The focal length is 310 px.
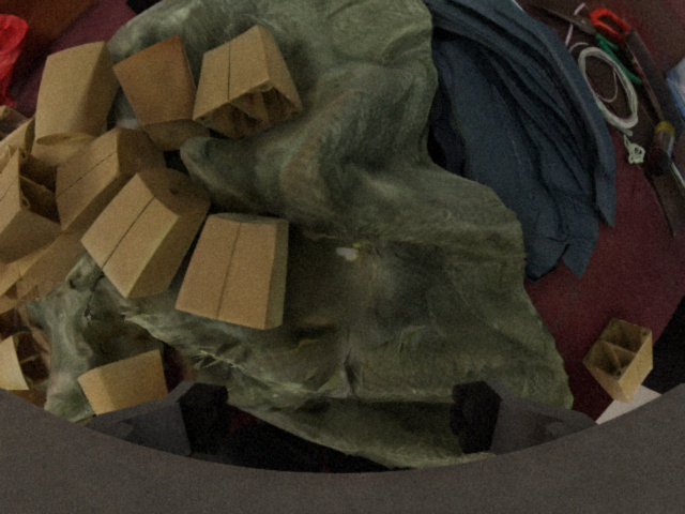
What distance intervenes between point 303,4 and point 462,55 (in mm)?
124

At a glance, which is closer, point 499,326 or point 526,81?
point 526,81

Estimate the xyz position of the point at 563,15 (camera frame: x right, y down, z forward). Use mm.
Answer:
(232, -253, 194)

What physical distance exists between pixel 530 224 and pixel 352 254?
132 millimetres

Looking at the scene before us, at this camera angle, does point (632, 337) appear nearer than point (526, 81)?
No

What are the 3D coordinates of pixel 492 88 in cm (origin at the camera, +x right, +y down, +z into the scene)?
(10.5, -11.8, 17.7)

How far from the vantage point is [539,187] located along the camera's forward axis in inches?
7.17

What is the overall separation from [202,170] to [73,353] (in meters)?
0.18

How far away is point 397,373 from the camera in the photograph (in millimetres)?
163

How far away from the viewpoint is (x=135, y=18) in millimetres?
153

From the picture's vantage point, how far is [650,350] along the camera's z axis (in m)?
0.17

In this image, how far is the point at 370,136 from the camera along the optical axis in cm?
15.6

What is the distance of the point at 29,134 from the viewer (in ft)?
0.52

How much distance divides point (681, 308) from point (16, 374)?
0.94 metres

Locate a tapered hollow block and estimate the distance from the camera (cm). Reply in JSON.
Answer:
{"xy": [238, 73], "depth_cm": 15.4}

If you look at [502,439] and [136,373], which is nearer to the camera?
[502,439]

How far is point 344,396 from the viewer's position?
159 mm

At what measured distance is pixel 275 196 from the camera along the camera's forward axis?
0.621 feet
